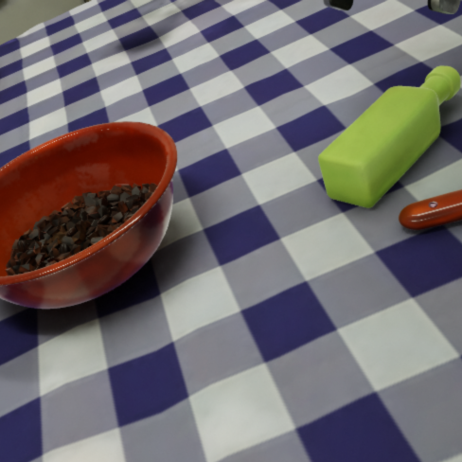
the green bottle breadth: 1.7 inches.
